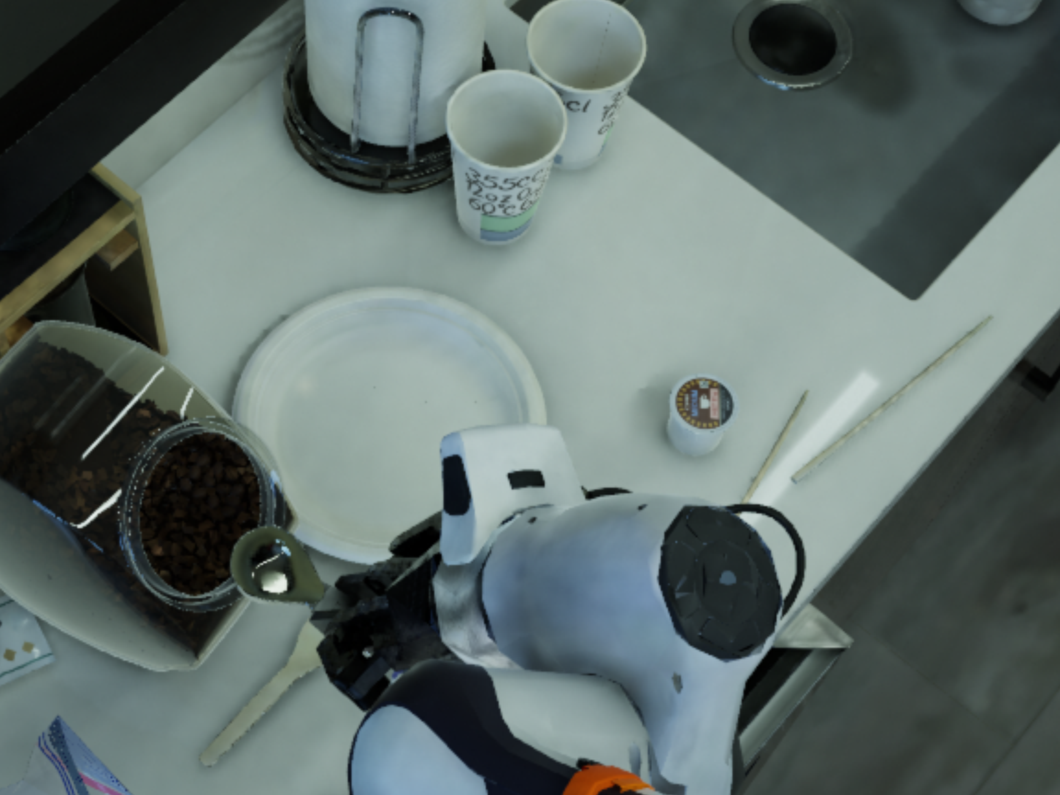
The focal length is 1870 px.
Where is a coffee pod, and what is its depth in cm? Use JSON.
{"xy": [713, 413], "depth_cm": 133.4}
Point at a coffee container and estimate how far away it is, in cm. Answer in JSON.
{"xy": [107, 575], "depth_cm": 115.1}
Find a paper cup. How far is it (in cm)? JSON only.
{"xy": [569, 50], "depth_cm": 142.9}
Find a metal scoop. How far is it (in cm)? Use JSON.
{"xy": [265, 554], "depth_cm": 113.8}
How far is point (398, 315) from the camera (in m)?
1.39
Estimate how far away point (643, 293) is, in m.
1.42
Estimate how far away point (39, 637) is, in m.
1.29
